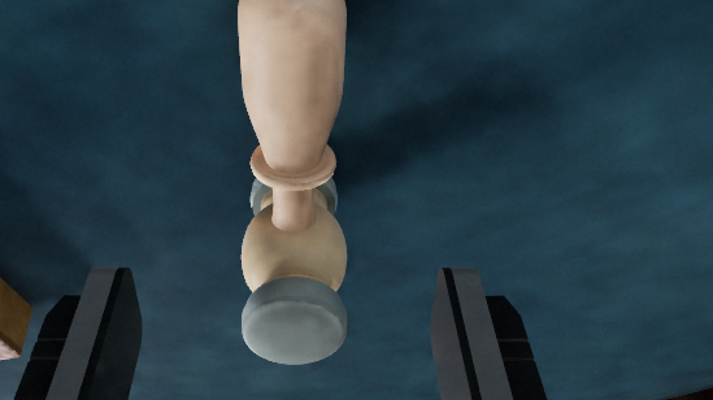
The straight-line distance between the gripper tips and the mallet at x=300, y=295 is 2.8 inches.
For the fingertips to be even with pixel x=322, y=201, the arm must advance 4.1 inches.
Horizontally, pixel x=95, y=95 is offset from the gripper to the left.
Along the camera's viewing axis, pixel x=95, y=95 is 9.7 inches out.
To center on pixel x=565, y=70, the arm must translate right.
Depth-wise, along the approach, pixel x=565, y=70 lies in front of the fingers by 4.2 inches.
